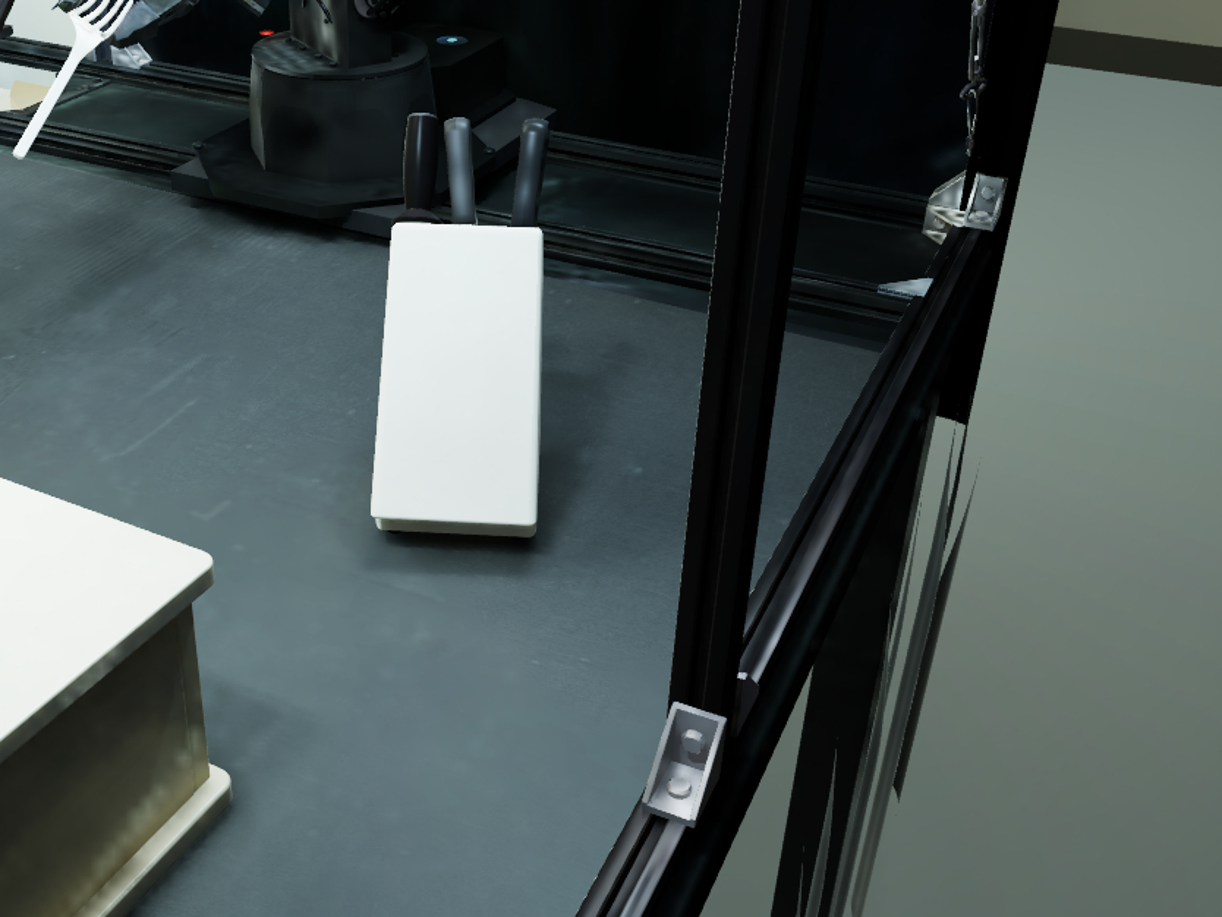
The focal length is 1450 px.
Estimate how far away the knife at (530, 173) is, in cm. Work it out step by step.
Real size ≈ 5.1 cm
Opposite edges: (524, 226), (537, 118)
Size in the image = sqrt((537 - 524)^2 + (226 - 118)^2) = 109 px
Distance = focal length * real size / size in the image = 1450 * 5.1 / 109 = 67.8 cm
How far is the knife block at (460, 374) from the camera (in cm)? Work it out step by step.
Real size ≈ 14.3 cm
Opposite edges: (453, 533), (467, 224)
Size in the image = sqrt((467 - 453)^2 + (533 - 224)^2) = 309 px
Distance = focal length * real size / size in the image = 1450 * 14.3 / 309 = 67.1 cm
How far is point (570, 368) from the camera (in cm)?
83.3
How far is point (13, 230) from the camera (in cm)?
99.4
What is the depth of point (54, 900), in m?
0.466
